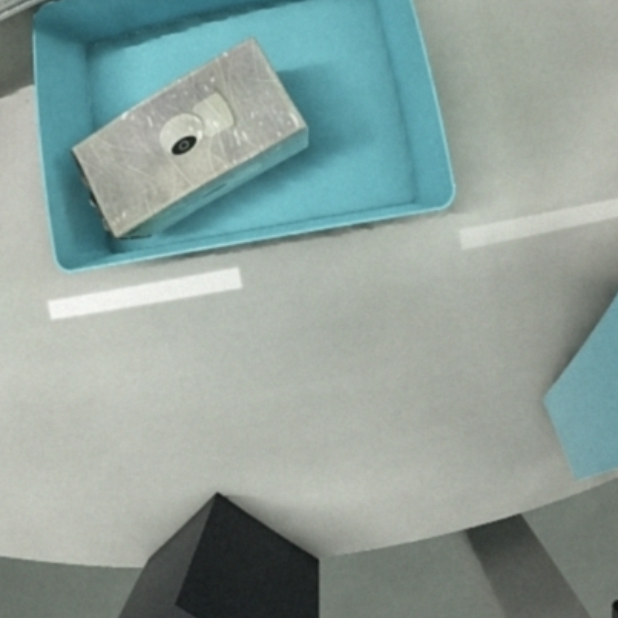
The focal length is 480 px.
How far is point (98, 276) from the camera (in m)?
0.452
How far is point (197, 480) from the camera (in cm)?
45.4
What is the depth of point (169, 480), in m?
0.456
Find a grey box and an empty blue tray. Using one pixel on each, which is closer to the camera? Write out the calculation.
Grey box: at (164, 144), depth ≈ 34.5 cm
Empty blue tray: at (615, 402), depth ≈ 25.2 cm
Comparison: 25.2 < 34.5
Closer to the camera: empty blue tray
